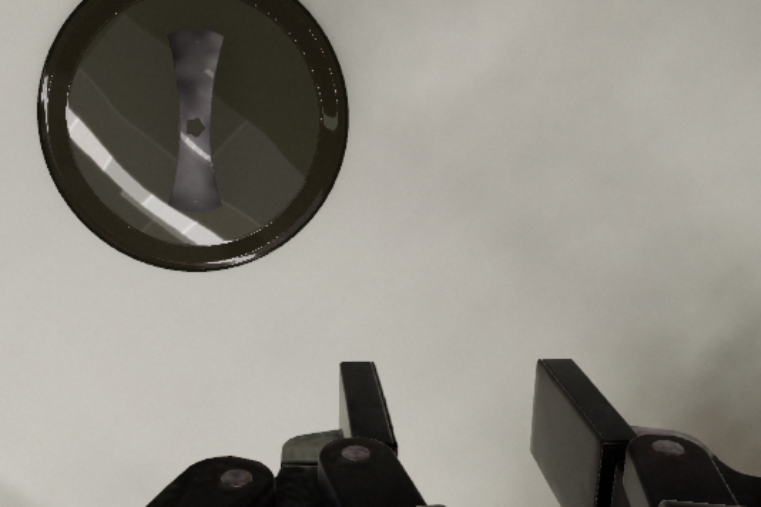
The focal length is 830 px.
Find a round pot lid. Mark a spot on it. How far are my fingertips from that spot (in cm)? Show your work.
Where the fingertips would meet: at (451, 404), depth ≈ 17.1 cm
Round pot lid: at (150, 126), depth ≈ 29.2 cm
Ahead = object depth - fingertip depth = 29.2 - 17.1 = 12.1 cm
Right of the fingertips ≈ -8.2 cm
Down from the fingertips ≈ -8.0 cm
Distance = √(ahead² + right² + down²) = √(12.1² + (-8.2)² + (-8.0)²) = 16.7 cm
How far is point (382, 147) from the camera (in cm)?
31.3
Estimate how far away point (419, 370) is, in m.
0.34
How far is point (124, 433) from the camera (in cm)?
33.2
